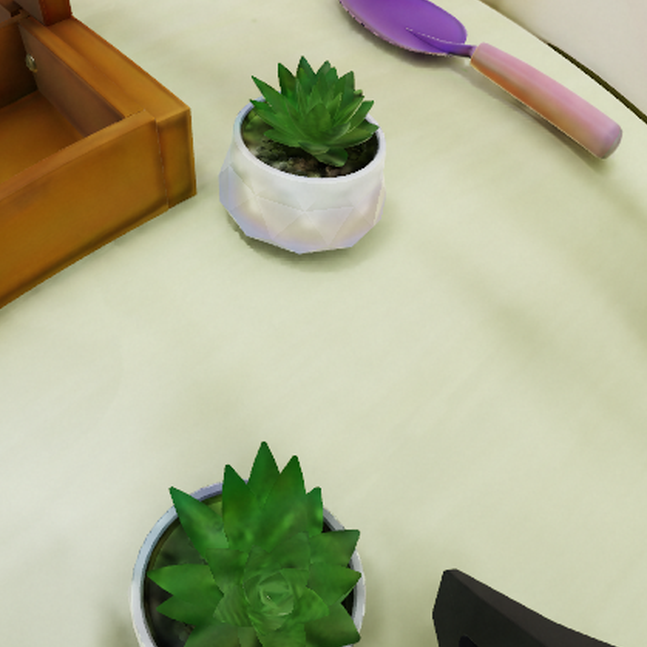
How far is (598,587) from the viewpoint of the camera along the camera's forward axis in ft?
0.55

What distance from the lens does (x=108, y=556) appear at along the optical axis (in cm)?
15.0

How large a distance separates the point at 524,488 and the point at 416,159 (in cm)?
15.8

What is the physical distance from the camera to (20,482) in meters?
0.16

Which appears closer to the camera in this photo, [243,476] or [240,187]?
[243,476]

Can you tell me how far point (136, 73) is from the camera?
19.8 cm

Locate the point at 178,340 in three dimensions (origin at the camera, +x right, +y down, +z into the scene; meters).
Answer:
(-0.051, 0.006, 0.192)

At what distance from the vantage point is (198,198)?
22.9 cm

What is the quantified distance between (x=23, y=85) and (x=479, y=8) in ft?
1.07

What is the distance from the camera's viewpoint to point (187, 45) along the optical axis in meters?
0.29

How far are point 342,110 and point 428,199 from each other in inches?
2.83

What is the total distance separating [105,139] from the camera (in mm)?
173

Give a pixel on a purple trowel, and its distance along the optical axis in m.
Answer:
(403, 17), 0.336 m

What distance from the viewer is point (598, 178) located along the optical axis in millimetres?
284

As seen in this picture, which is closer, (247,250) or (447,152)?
(247,250)

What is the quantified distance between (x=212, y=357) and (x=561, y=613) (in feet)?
0.50

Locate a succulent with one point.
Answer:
[240,564]

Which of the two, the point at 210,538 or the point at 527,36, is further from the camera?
the point at 527,36

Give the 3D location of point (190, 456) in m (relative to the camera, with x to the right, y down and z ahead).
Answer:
(-0.043, 0.043, 0.171)
